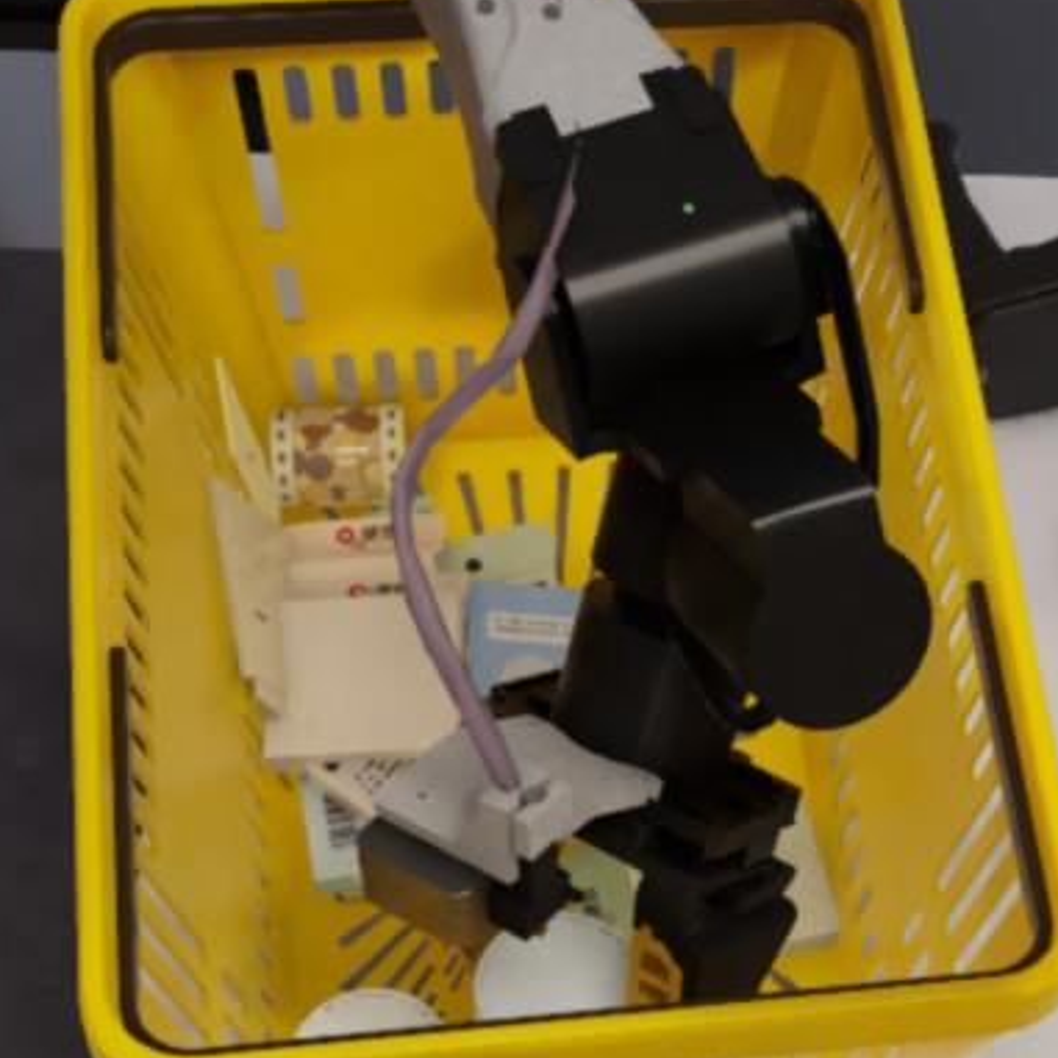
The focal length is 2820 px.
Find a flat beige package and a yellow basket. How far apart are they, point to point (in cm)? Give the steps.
Flat beige package: pixel (254, 626), depth ~ 100.6 cm
Yellow basket: pixel (429, 259), depth ~ 106.6 cm
Difference across the image ~ 15.3 cm
Depth difference = 106.6 - 100.6 = 6.0 cm
Straight-line distance = sqrt(difference across the image**2 + depth difference**2) = sqrt(15.3**2 + 6.0**2) = 16.4 cm
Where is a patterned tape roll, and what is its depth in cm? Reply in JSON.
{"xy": [312, 440], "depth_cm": 108.7}
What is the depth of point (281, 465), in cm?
108.6
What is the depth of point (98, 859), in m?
0.788
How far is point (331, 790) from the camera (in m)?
1.012
